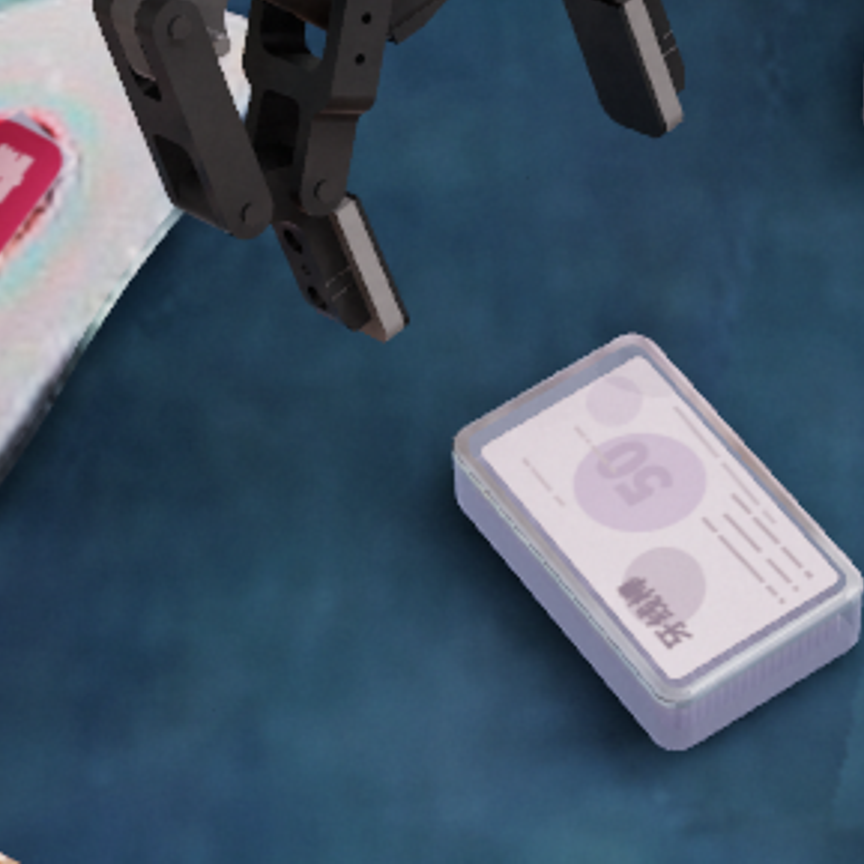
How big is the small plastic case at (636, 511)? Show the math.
Actual size ≈ 9.4 cm
Endpoints: (533, 386), (784, 690)
Apparent size = √((784 - 533)² + (690 - 386)²) = 394 px
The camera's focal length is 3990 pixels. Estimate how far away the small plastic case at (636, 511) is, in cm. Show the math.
Distance = focal length · actual size / apparent size = 3990 · 9.4 / 394 = 95.2 cm
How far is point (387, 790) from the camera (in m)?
0.923
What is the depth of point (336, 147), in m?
0.856
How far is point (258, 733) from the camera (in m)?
0.936
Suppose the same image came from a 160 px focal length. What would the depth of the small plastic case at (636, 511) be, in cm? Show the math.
Distance = focal length · actual size / apparent size = 160 · 9.4 / 394 = 3.8 cm
